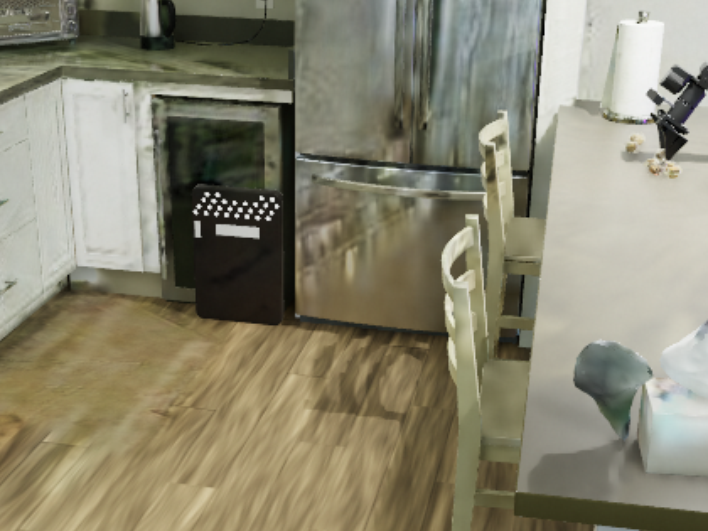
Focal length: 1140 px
1. Depth ordering question: the white paper towel roll at column 639, row 39 in front of the spot at pixel column 484, row 396 relative to the camera? Write 1 for yes and 0 for no.
0
2. Depth ordering question: the spot at pixel column 241, row 209 in front of the wooden chair at column 486, row 417 relative to the camera? Write 1 for yes and 0 for no.
0
3. Depth ordering question: the spot at pixel column 606, row 258 in front of the spot at pixel column 417, row 189 relative to the camera? Write 1 for yes and 0 for no.
1
4. Depth ordering question: the spot at pixel column 580, row 177 in front of the spot at pixel column 314, row 167 relative to the camera? Write 1 for yes and 0 for no.
1
5. What distance is the spot at pixel column 108, row 423 from the camera at in cm?
That's 363 centimetres.
6. Please give distance of the wooden chair at column 486, row 417 from the spot at pixel column 108, row 423. Report lengths in cm.
~163 centimetres
7. How far off is the white paper towel roll at column 639, row 39 from the spot at pixel column 417, row 189 in cm?
90 centimetres
8. Distance from the spot at pixel column 580, row 177 to the spot at pixel column 606, row 258 in cm?
About 63 centimetres, straight-line.
